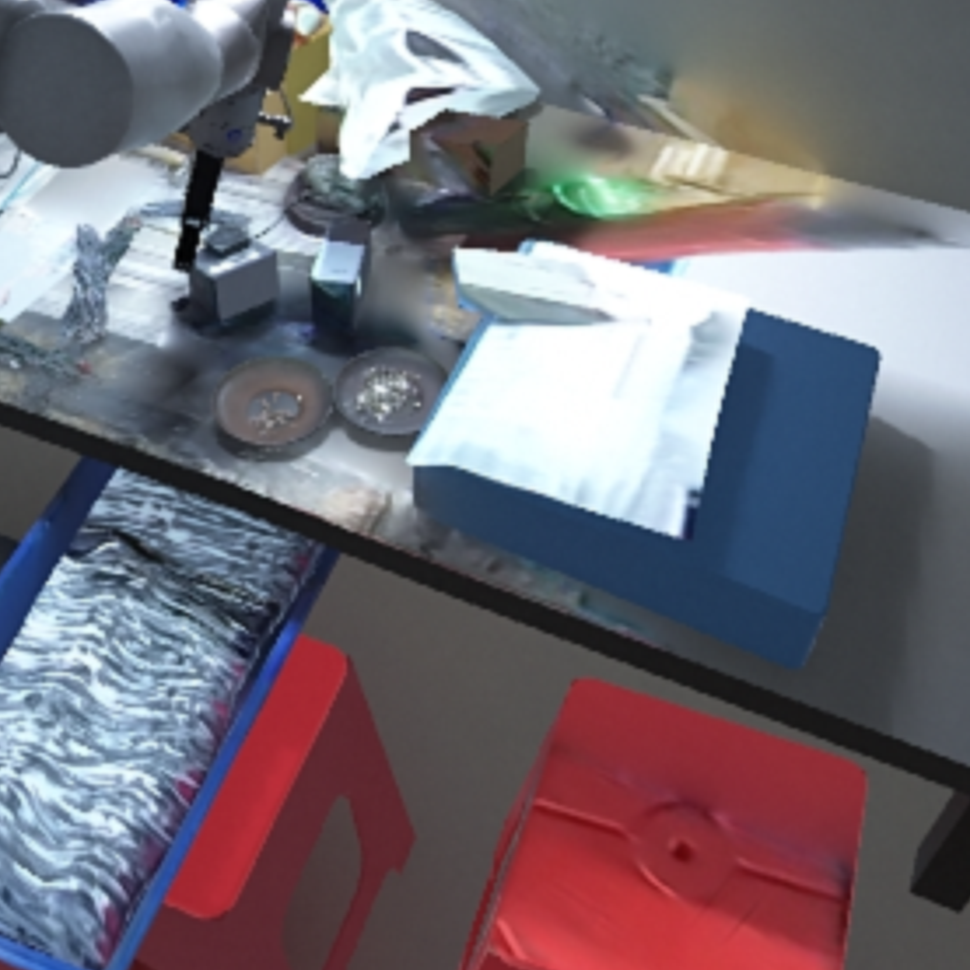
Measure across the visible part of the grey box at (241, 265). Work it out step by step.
Real size ≈ 10.2 cm
Opposite edges: (189, 288), (276, 250)
Size in pixels = sqrt((276 - 189)^2 + (288 - 250)^2) = 95 px
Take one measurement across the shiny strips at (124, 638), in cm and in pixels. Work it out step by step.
Real size ≈ 16.6 cm
Opposite edges: (35, 599), (188, 666)
Size in pixels = sqrt((188 - 35)^2 + (666 - 599)^2) = 167 px
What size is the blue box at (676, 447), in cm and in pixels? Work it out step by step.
Real size ≈ 35.8 cm
Opposite edges: (459, 363), (846, 513)
Size in pixels = sqrt((846 - 459)^2 + (513 - 363)^2) = 415 px
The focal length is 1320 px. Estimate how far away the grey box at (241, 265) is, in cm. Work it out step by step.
Distance = focal length * real size / size in pixels = 1320 * 10.2 / 95 = 141.7 cm
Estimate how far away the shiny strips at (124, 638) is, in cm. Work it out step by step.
Distance = focal length * real size / size in pixels = 1320 * 16.6 / 167 = 131.2 cm
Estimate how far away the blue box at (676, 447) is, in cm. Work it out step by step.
Distance = focal length * real size / size in pixels = 1320 * 35.8 / 415 = 113.9 cm
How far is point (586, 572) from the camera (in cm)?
112.6
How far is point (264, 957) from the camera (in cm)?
121.3
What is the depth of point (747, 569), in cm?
105.3
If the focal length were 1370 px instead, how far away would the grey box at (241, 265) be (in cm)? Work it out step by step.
Distance = focal length * real size / size in pixels = 1370 * 10.2 / 95 = 147.1 cm
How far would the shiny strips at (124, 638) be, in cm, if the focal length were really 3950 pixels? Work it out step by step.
Distance = focal length * real size / size in pixels = 3950 * 16.6 / 167 = 392.6 cm
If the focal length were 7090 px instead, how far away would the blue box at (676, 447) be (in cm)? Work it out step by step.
Distance = focal length * real size / size in pixels = 7090 * 35.8 / 415 = 611.6 cm
